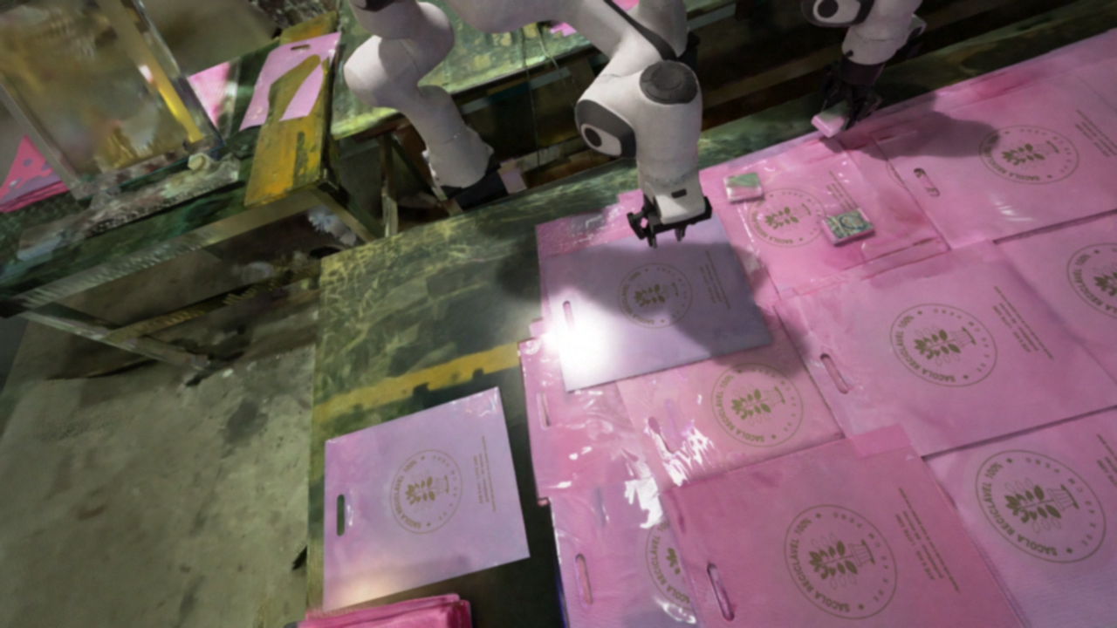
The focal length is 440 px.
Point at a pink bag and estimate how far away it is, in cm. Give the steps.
Location: (976, 370)
Opposite edges: (820, 390), (1058, 319)
Size in the image = √((1058 − 820)² + (390 − 319)²) = 248 px
Actual size ≈ 40.9 cm
Depth = focal length × actual size ÷ size in the image = 440 × 40.9 ÷ 248 = 72.6 cm
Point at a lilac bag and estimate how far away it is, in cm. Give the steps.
Location: (654, 317)
Opposite edges: (553, 322), (744, 277)
Size in the image = √((744 − 553)² + (322 − 277)²) = 196 px
Actual size ≈ 41.0 cm
Depth = focal length × actual size ÷ size in the image = 440 × 41.0 ÷ 196 = 92.0 cm
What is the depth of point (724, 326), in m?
0.874
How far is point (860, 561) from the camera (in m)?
0.673
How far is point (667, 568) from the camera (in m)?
0.730
